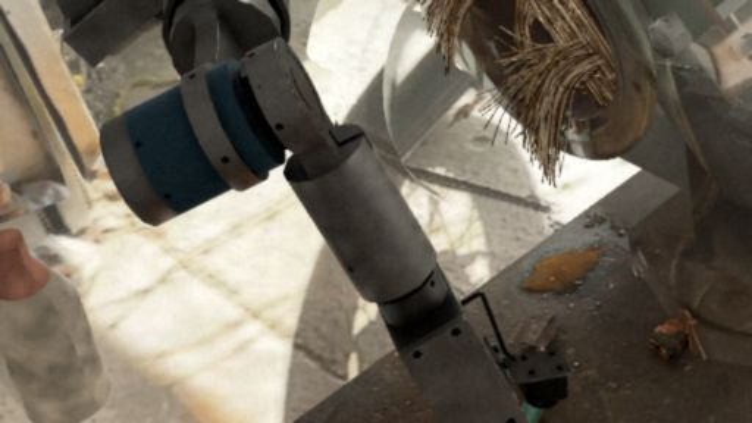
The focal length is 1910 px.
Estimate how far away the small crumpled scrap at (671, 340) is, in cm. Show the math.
Real span ~ 2.4 cm
Edges: (660, 353), (683, 327)
Span in pixels = sqrt((683 - 660)**2 + (353 - 327)**2) = 35 px
Distance = focal length * real span / span in pixels = 1910 * 2.4 / 35 = 131.0 cm
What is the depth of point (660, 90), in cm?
120.7
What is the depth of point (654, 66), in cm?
117.4
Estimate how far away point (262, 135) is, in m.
0.951
